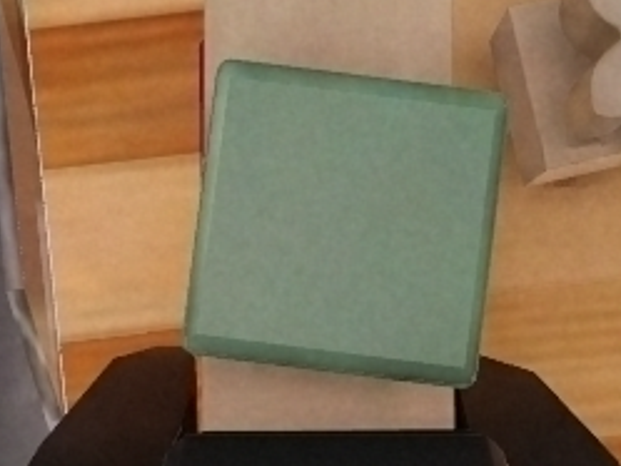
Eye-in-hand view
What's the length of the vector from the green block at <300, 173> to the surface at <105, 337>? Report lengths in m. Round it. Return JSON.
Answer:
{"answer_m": 0.14}
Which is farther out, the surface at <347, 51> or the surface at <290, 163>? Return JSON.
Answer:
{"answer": "surface at <347, 51>"}
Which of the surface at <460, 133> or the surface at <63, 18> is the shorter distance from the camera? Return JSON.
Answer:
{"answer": "surface at <460, 133>"}
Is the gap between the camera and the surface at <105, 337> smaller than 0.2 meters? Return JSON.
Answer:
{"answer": false}
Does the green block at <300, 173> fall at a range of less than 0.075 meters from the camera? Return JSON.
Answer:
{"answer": false}
